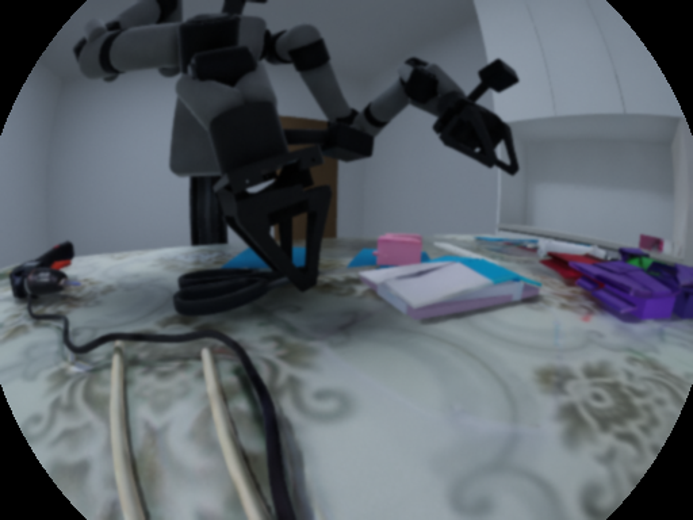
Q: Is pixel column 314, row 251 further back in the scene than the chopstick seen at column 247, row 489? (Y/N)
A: Y.
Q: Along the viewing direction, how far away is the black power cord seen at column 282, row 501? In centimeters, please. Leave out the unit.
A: 3.6
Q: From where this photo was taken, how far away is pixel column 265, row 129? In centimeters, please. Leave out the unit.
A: 15.3
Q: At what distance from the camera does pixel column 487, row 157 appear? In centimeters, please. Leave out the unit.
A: 25.2
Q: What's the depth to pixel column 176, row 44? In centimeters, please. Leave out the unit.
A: 14.4
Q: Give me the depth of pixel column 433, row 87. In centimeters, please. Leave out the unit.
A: 31.2
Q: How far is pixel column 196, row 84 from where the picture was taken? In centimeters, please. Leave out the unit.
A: 13.8
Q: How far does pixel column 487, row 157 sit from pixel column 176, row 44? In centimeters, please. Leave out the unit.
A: 36.5
